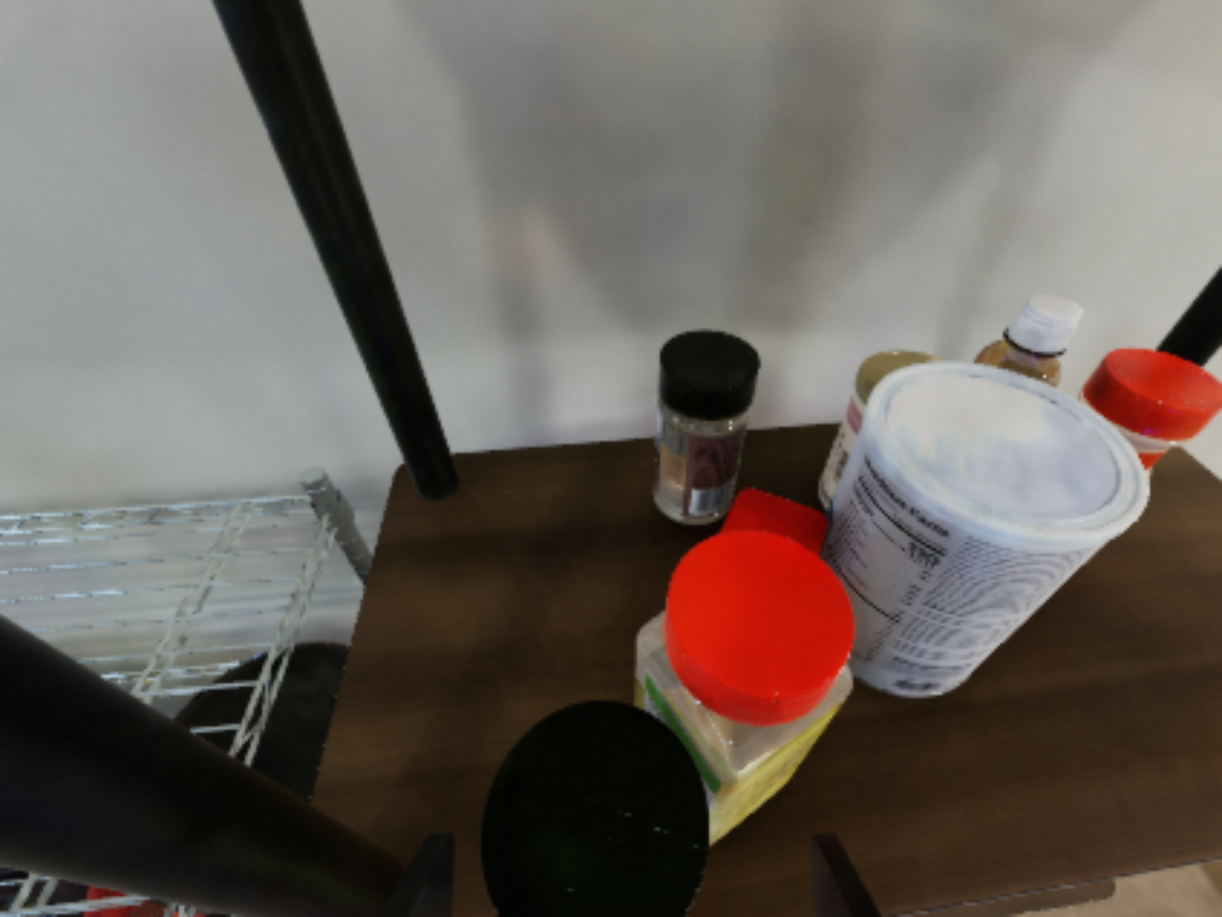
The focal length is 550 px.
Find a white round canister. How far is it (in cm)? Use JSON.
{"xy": [943, 604], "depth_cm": 22.7}
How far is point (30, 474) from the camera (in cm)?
51.0
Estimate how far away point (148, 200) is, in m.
0.369
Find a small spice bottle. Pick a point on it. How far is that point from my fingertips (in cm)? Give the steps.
Where the fingertips would meet: pixel (633, 838), depth ≈ 14.6 cm
Small spice bottle: pixel (693, 485), depth ≈ 33.6 cm
Ahead = object depth - fingertip depth = 33.6 - 14.6 = 19.0 cm
Right of the fingertips ≈ 3.5 cm
Down from the fingertips ≈ -8.2 cm
Straight-line distance = √(ahead² + right² + down²) = √(19.0² + 3.5² + (-8.2)²) = 21.0 cm
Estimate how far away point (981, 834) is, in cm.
24.4
